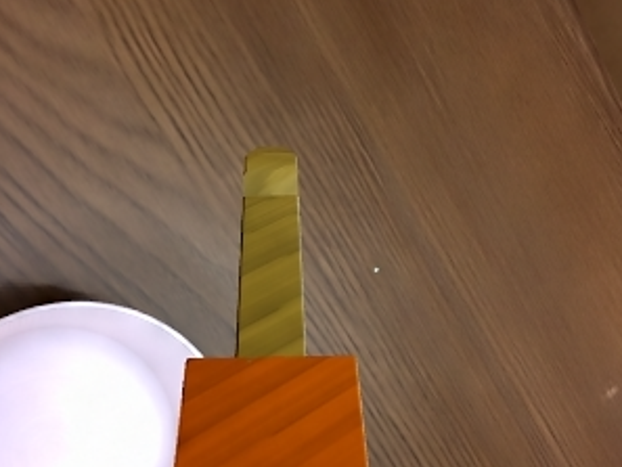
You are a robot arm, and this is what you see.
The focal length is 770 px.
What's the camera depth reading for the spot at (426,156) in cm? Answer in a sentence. The camera's distance to the spot at (426,156) comes out to 39 centimeters.
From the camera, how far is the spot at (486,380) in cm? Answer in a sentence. From the lens, the spot at (486,380) is about 41 centimeters away.
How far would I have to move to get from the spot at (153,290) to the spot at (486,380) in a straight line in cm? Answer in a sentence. The spot at (153,290) and the spot at (486,380) are 19 centimeters apart.
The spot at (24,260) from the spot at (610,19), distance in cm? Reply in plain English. Straight-line distance, the spot at (24,260) to the spot at (610,19): 33 centimeters.
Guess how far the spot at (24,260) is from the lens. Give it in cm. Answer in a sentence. The camera's distance to the spot at (24,260) comes out to 29 centimeters.
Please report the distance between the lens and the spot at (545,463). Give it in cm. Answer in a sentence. In camera coordinates, the spot at (545,463) has a depth of 43 centimeters.
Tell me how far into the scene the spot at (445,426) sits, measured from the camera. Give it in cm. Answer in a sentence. From where the picture was taken, the spot at (445,426) is about 39 centimeters away.
